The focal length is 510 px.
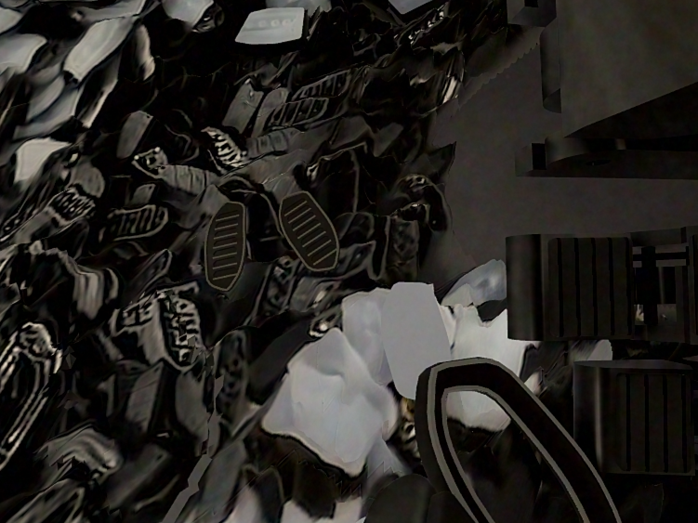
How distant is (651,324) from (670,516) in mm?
102

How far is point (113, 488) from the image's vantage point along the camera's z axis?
0.795ft

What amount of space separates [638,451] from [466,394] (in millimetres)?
118

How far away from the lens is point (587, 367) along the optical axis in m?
0.108

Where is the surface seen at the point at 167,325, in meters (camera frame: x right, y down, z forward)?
(-0.093, 0.034, 0.274)

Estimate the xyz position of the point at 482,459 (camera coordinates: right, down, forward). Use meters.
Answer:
(0.050, 0.074, 0.184)

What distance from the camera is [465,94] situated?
30.2 centimetres

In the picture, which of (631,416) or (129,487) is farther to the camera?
(129,487)

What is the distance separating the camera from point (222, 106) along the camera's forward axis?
1.101ft

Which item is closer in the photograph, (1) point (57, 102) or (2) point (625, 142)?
(2) point (625, 142)

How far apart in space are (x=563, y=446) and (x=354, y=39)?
29.4 cm

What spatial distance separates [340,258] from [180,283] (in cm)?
9.0

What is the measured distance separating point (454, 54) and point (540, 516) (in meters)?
0.243

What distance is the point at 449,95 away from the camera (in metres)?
0.305

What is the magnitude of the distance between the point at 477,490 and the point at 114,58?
1.081 ft

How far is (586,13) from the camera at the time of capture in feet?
0.156

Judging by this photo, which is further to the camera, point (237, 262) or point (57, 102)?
point (57, 102)

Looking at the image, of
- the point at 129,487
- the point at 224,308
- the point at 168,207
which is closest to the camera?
the point at 129,487

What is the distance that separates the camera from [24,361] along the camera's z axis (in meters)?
0.278

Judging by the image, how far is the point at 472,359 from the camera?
0.111 metres

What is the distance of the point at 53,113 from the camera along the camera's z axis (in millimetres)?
351

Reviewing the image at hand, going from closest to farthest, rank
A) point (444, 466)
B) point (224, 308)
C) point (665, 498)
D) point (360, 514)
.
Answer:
point (444, 466), point (665, 498), point (360, 514), point (224, 308)

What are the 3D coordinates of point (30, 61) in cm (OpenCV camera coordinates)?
(-20.3, -12.8, 35.0)
